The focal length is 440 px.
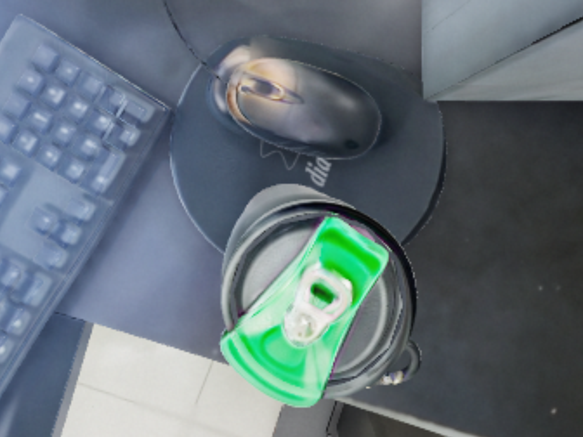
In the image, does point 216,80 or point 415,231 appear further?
point 415,231

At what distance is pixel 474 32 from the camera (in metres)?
0.250

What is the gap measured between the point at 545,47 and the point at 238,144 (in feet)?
0.664

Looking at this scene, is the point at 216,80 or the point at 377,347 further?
the point at 216,80

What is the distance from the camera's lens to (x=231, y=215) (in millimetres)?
330

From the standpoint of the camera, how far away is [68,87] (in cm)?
28.7

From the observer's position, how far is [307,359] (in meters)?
0.150

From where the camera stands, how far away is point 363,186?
1.083 feet

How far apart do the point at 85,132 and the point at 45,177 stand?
0.138 feet

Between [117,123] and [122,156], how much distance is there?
0.023 metres

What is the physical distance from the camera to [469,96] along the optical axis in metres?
0.309

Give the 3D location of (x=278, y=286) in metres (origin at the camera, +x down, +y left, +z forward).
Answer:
(0.021, 0.005, 0.149)

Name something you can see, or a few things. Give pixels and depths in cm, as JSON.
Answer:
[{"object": "computer mouse", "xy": [309, 118], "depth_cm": 29.0}]

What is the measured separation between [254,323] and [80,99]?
0.743 ft

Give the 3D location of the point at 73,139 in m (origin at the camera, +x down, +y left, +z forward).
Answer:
(-0.057, 0.152, 0.294)

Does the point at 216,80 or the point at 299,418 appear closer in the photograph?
the point at 216,80

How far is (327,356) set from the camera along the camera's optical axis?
148mm

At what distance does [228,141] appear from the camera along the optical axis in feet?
1.053
